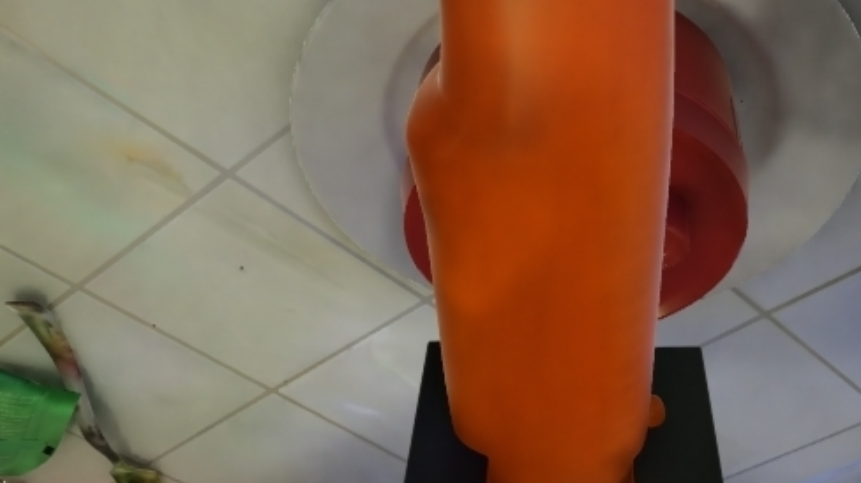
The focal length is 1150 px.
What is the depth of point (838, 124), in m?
0.421
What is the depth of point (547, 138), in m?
0.069
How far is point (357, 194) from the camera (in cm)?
44.8
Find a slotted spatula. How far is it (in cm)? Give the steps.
Position in the image: (509, 159)
Opposite edges: (409, 160), (670, 163)
Apparent size = sqrt((670 - 409)^2 + (163 - 160)^2) = 261 px
Physical size: about 1.7 cm
Distance from the camera = focal length * physical size / apparent size = 1150 * 1.7 / 261 = 7.5 cm
